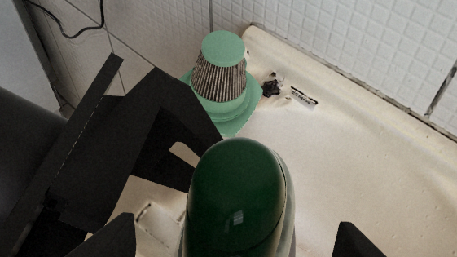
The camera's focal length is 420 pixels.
Figure out whether pixel x=10, y=204 lies left or right of the hand.
Answer:
left
Looking at the gripper, is pixel x=283, y=117 off to its left or its right?
Answer:
right
how far is the white bottle seen at x=252, y=218 off the gripper centerline, left or right?
Answer:
right: 5 millimeters
sideways + vertical offset from gripper axis to pixel x=217, y=214
Answer:
left: 5 millimeters / up: 1 millimeter
By how much should the gripper move forward to bring its tips level with the white bottle seen at x=252, y=218?
Answer:
about 7 millimeters
Would the gripper still be short of pixel x=283, y=117 after advancing 700 millimeters in the direction it points? Reply YES or NO.
Answer:
NO
